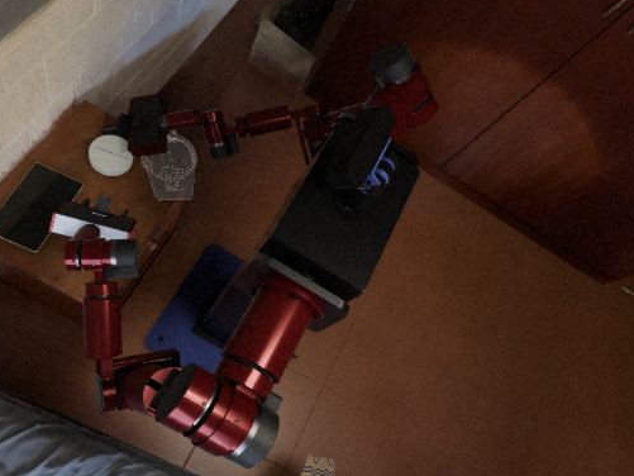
Q1. How far is the clear acrylic globe plate at (180, 160) from where the picture was taken? [m]
A1. Around 1.56 metres.

Q2. Please verify whether the lens is less than 3 metres from the black bag at (300, 12).
A2. yep

Q3. The small beige box at (276, 47) — depth? [m]
A3. It's 2.29 metres away.

Q4. Let me know the depth of the black tablet at (27, 228). [m]
A4. Looks like 1.38 metres.

Q5. Give an estimate of the distance between the small beige box at (276, 47) and the spot at (311, 256). [m]
A5. Close to 1.59 metres.

Q6. Q: distance between the clear acrylic globe plate at (180, 160) and the spot at (243, 399)? [m]
A6. I get 0.86 metres.

